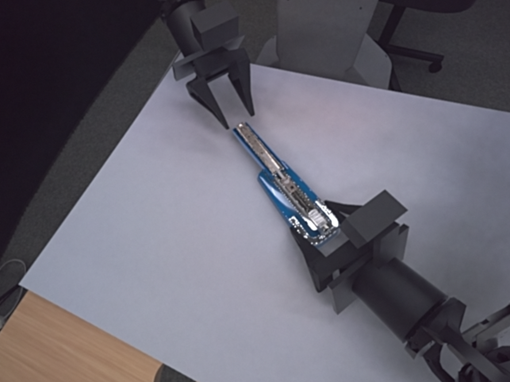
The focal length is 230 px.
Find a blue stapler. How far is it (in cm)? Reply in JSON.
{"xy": [295, 199], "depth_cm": 31.2}
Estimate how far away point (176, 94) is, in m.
0.441
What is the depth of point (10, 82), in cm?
94.8
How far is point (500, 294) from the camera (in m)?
0.269
